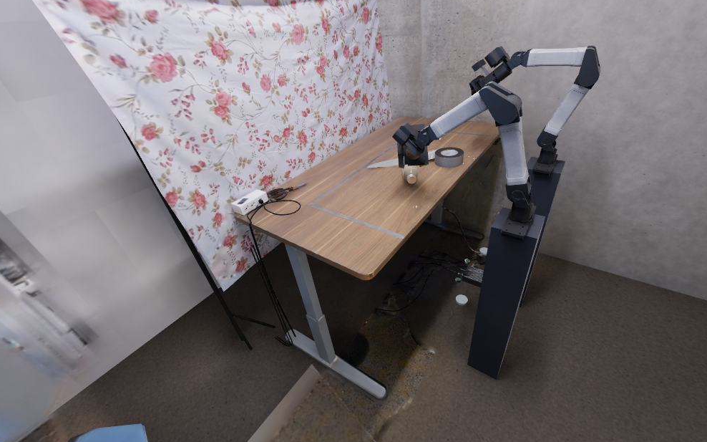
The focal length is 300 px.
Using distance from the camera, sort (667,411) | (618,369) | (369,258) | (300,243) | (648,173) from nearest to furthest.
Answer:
(369,258)
(300,243)
(667,411)
(618,369)
(648,173)

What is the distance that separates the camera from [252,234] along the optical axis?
1218mm

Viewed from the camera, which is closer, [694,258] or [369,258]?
[369,258]

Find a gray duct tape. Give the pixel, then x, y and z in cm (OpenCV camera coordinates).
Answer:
(441, 157), at (42.0, -30.3, 139.2)

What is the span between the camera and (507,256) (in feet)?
3.366

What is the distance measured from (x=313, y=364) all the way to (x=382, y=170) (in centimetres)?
109.5

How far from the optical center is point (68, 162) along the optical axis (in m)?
1.363

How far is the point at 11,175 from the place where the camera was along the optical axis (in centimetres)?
123.7

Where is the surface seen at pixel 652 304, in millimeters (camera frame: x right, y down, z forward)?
(1683, 469, 1633)

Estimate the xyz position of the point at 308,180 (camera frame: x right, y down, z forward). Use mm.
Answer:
(-220, -200, 1470)

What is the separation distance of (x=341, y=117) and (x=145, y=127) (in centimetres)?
101.7

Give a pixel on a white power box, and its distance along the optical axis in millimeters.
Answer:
[244, 202], 1262 millimeters

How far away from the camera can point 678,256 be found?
159.4 centimetres

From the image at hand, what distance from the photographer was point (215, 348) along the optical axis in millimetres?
1760

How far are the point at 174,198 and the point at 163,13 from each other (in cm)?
57.2

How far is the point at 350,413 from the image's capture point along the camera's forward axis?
1.373m

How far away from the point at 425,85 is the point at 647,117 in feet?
3.847

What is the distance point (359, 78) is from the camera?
1.775m

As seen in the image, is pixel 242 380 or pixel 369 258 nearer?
pixel 369 258
